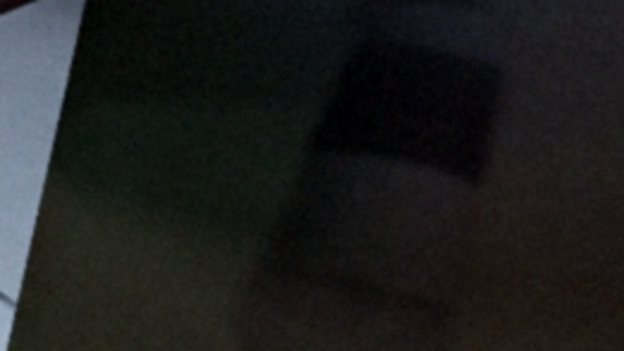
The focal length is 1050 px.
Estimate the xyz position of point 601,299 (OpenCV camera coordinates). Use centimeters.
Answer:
(2.7, 1.2, 9.9)

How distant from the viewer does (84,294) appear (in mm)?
99

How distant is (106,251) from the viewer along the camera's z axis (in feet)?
0.337

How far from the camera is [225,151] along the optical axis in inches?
4.39

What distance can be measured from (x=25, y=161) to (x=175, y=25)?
0.076m

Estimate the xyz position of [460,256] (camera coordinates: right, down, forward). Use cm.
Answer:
(1.5, 0.8, 10.3)

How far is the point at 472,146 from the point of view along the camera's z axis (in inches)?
4.43

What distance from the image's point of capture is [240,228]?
0.105 m

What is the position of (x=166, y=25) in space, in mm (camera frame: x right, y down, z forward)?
(-17, -17, 122)

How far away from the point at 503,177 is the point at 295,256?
0.078 feet

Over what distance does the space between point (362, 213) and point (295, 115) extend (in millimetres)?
15

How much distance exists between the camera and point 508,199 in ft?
0.354

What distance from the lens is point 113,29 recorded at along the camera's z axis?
0.121 metres

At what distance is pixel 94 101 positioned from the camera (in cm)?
11.5

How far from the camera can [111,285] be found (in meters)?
0.100
